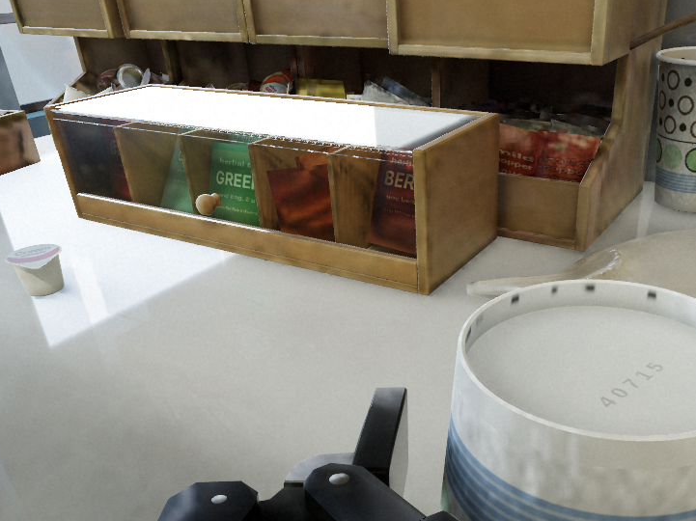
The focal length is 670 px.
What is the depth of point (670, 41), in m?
0.59
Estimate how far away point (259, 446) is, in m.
0.31
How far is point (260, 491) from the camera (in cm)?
28.6
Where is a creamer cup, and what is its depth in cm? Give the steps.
Location: (41, 276)
Opposite edges: (32, 245), (36, 296)
Size in the image = sqrt((36 - 32)^2 + (296 - 245)^2) = 51 px
Actual size ≈ 3.7 cm
Depth = focal length * actual size / size in the image = 670 * 3.7 / 51 = 48.6 cm
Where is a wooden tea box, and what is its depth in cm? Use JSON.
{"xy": [318, 202], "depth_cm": 45.1}
